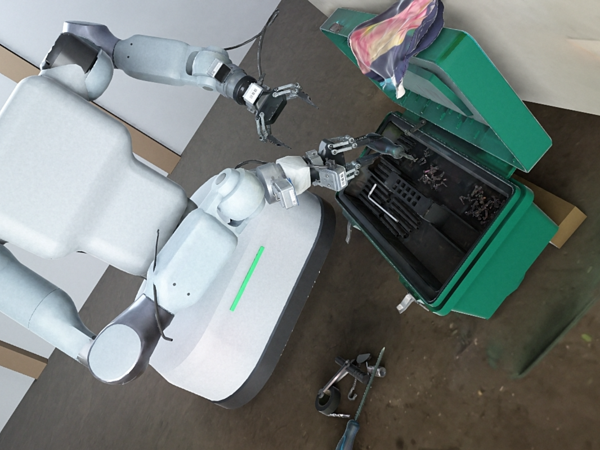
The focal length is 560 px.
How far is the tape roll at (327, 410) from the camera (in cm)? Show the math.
True span ≈ 5.7 cm
Edge pixels: (320, 412), (335, 387)
Span in the image = √((335 − 320)² + (412 − 387)²) = 29 px
Depth = focal length × true span / span in the image = 560 × 5.7 / 29 = 110.1 cm
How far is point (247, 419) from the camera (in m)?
1.379
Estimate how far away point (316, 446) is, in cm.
113.5
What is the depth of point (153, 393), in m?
1.909
